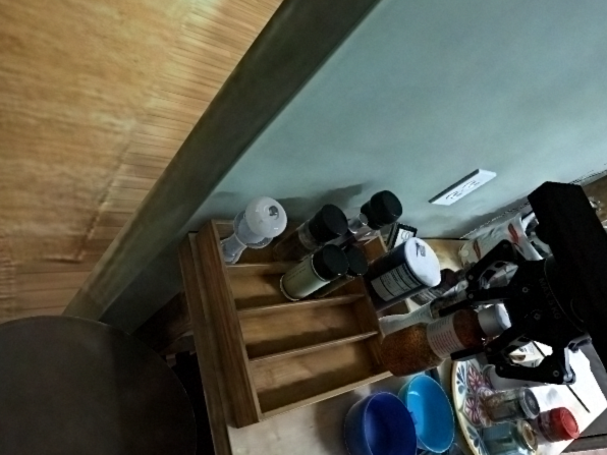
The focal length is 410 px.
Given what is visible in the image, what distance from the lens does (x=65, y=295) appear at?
133.0 centimetres

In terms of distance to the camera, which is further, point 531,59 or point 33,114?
point 33,114

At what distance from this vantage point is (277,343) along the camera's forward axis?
0.59 m

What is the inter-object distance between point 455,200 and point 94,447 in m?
0.76

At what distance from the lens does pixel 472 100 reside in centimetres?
50.5

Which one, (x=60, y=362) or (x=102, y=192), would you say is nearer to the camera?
(x=60, y=362)

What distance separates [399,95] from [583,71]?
262 mm

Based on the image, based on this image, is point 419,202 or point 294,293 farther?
point 419,202

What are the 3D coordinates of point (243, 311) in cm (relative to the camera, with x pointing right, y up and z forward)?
(-7.7, -10.9, 54.3)

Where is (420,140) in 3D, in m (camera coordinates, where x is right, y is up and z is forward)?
(0.161, 0.119, 0.564)

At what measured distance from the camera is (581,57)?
1.590ft

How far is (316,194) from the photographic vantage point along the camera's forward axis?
24.55 inches

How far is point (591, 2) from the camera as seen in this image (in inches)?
15.78

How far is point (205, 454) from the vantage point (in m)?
0.82

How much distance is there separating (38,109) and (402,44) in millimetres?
1622

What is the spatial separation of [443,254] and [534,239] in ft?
0.76

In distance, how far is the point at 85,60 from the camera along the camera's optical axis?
1799 mm
